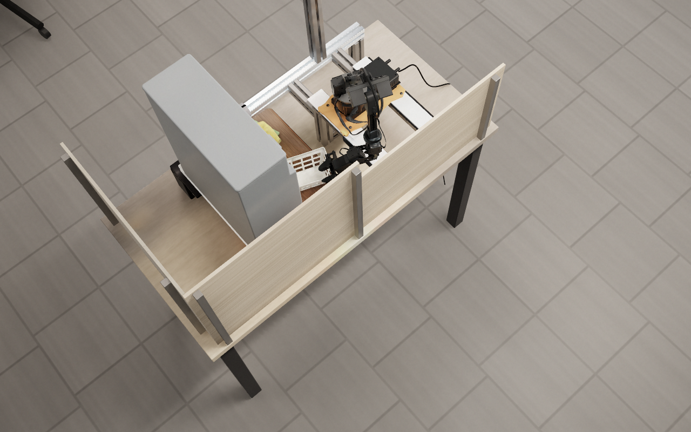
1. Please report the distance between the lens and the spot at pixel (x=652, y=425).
About 2.7 m from the camera.
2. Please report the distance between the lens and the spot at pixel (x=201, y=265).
About 2.2 m from the camera.
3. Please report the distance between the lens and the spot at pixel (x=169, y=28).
About 3.5 m from the camera.
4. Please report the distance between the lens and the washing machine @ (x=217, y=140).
About 1.7 m from the camera.
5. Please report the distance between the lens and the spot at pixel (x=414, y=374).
About 2.8 m from the camera.
